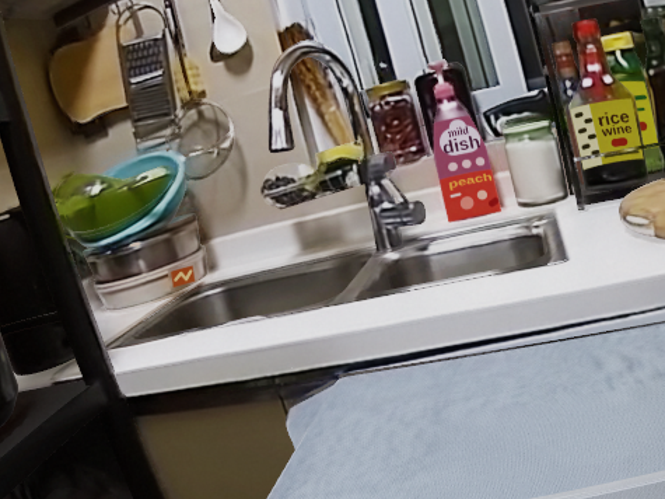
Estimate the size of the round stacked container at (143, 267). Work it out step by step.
Real size ≈ 23.4 cm
Edge pixels: (94, 284), (203, 245)
Size in pixels = √((203 - 94)² + (284 - 245)²) = 116 px
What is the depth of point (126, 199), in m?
1.179
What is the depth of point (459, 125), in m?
1.153
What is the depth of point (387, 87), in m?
1.239
